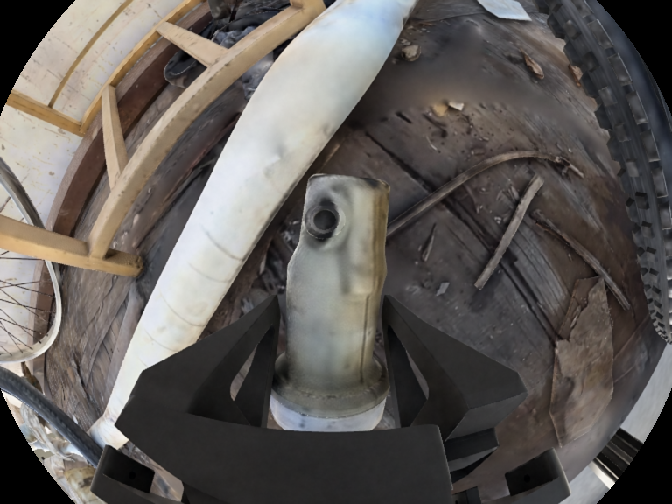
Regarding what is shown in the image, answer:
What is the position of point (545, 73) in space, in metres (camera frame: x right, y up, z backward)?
(0.251, 0.213, -0.167)

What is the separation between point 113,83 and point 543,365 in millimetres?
703

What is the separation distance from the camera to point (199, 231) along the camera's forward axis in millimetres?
144

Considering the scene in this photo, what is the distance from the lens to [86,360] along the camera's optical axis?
26.9 centimetres

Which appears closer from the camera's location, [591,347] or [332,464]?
[332,464]

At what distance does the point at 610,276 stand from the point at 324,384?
0.28 meters

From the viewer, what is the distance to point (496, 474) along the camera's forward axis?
0.14 metres

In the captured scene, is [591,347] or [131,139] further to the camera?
[131,139]

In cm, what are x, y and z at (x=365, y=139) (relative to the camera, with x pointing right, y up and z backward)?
(2.6, 9.9, -20.3)

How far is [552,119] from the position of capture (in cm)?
16.5

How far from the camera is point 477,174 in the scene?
0.592 feet

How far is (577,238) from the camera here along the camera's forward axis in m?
0.15

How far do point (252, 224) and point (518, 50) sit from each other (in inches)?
14.32

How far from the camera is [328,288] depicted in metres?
0.09

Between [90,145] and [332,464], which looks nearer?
[332,464]

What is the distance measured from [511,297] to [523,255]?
0.04m

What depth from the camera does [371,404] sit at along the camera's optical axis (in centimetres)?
9.1

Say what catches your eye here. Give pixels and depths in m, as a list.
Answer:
- white rim wheel [57, 276]: 0.269 m
- white wrapped pipe [284, 122]: 0.130 m
- grey stick [526, 199]: 0.162 m
